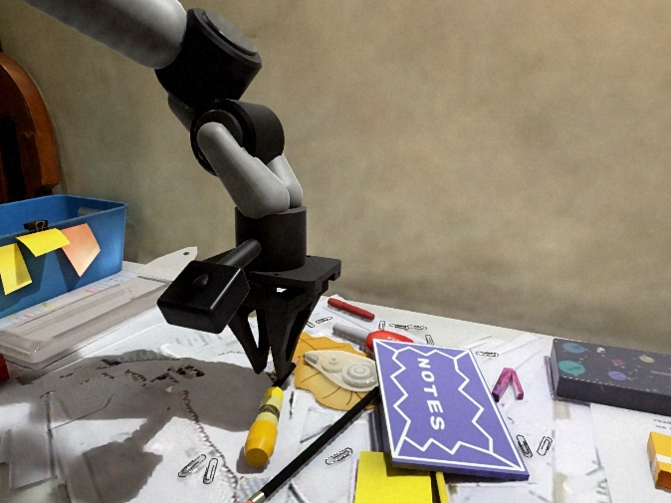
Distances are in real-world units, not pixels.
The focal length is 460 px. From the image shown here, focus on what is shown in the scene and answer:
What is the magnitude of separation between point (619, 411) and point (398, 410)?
186 mm

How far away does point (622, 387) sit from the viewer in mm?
371

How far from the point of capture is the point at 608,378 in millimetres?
382

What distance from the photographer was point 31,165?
2.334 ft

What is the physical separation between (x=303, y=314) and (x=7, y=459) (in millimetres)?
232

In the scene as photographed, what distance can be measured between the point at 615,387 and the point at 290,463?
0.887 feet

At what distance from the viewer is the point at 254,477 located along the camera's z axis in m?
0.314

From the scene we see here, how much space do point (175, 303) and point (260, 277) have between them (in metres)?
0.078

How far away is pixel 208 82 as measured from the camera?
0.334 metres

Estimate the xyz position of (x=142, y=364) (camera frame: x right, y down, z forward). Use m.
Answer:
(-0.185, 0.108, 0.448)

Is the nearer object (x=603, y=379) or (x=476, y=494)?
(x=476, y=494)

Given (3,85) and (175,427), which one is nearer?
(175,427)

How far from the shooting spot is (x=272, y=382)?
0.417 m

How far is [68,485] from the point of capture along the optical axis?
30.8 centimetres

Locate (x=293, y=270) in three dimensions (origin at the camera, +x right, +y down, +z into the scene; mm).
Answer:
(-33, 15, 356)

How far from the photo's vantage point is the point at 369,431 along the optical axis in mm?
355

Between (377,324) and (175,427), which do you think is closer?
(175,427)
